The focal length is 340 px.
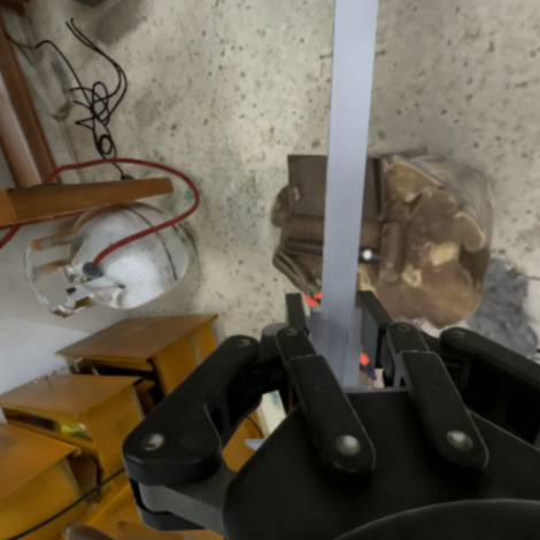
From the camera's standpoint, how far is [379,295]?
0.404m

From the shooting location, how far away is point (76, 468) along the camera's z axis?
2.858ft

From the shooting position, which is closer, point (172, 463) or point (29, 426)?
point (172, 463)

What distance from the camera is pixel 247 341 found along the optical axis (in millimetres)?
126

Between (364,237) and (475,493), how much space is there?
338 millimetres

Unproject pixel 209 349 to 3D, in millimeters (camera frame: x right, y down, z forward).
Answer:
(-184, 245, 1034)

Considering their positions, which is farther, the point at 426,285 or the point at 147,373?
the point at 147,373

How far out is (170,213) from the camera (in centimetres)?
107.7

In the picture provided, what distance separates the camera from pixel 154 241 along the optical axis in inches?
35.33

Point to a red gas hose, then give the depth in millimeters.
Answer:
[89, 162], 969 millimeters

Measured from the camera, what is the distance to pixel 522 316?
67.1 cm

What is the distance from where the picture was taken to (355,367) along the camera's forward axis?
174 millimetres

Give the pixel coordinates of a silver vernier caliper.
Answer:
[346, 178]

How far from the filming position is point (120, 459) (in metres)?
0.770

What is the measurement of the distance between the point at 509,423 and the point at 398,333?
0.044m

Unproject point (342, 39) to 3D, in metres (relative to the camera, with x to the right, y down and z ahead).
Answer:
(0.027, -0.086, 0.127)

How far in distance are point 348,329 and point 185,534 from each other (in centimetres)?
101.5

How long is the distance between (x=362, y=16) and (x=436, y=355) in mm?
124

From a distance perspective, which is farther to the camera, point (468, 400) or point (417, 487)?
point (468, 400)
